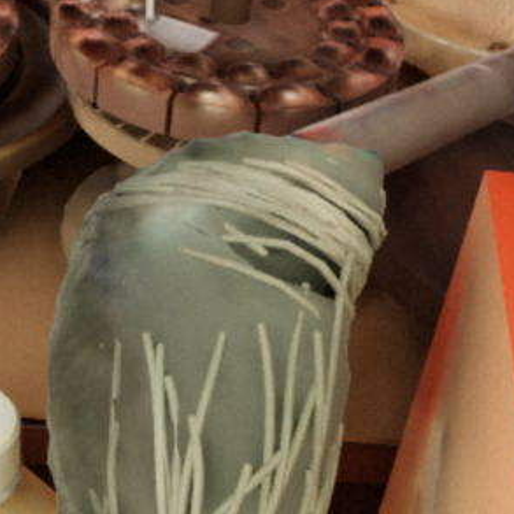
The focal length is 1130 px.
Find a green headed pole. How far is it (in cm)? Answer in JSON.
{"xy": [192, 297], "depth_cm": 27.2}
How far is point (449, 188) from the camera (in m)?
0.419
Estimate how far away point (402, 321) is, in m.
0.447
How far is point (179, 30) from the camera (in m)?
0.396
